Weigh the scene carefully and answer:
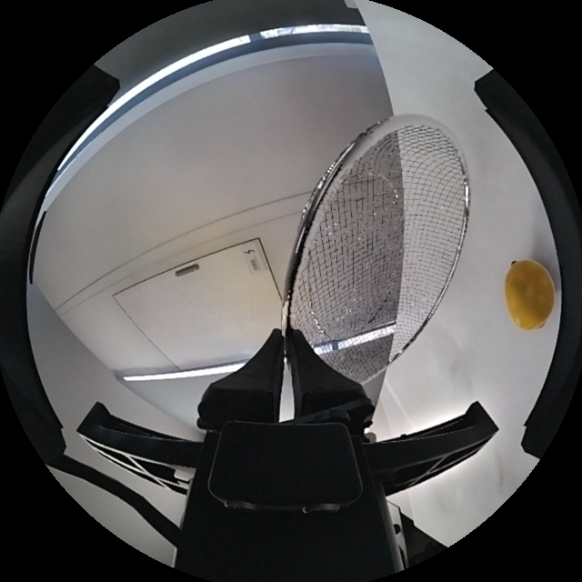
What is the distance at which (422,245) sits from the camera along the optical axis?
0.33m

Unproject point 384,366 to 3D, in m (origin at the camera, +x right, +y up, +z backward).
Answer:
(0.140, -0.114, -0.275)

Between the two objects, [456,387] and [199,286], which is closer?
[456,387]

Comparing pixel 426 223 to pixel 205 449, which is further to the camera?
pixel 426 223

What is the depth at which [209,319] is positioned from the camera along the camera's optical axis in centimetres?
106.9

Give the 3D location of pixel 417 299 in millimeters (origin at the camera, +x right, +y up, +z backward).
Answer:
(282, -19, -402)

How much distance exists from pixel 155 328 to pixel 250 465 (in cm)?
136.9

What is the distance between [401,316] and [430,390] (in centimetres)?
22.0

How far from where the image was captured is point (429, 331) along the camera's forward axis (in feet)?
1.21

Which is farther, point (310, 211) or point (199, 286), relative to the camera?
point (199, 286)

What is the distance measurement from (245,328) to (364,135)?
3.745 ft

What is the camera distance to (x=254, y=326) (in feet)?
3.69

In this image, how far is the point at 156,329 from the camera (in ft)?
3.57

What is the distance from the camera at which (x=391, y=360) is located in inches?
10.87

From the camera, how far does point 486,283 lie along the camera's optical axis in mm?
185

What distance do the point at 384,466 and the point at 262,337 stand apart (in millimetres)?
1200

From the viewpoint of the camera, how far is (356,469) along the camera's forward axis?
2.1 cm
